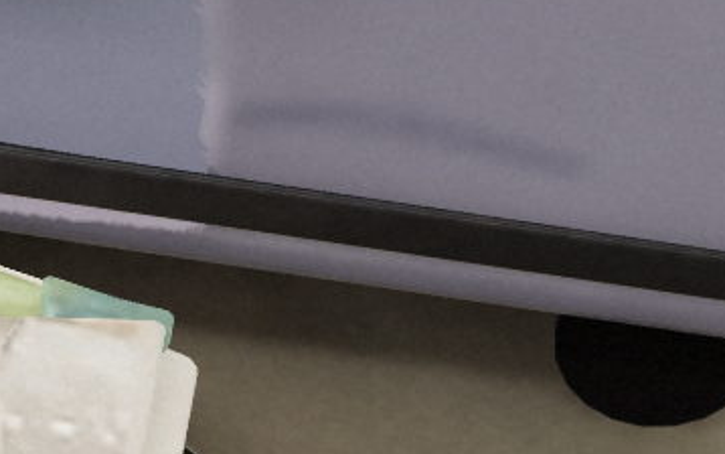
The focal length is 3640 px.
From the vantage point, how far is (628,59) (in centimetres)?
185.4

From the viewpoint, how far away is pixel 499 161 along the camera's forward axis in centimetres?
189.1

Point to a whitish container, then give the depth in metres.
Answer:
(43, 388), 1.733 metres

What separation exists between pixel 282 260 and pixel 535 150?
0.498 ft

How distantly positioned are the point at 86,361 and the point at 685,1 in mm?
354

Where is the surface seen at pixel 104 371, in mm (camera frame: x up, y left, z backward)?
(-70, 124, -1751)

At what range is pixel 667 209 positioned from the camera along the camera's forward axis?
6.260 feet

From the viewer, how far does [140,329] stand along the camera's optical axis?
70.19 inches

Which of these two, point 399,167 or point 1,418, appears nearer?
point 1,418

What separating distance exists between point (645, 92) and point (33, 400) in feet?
1.20

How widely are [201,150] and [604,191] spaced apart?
0.693 ft

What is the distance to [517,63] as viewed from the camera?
185.6cm

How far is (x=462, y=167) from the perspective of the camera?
6.214 feet

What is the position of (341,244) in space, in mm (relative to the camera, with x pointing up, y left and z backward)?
(-9, 11, -1919)

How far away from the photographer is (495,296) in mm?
1950

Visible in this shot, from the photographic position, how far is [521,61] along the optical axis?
1855 millimetres

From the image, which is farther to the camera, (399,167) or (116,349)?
(399,167)
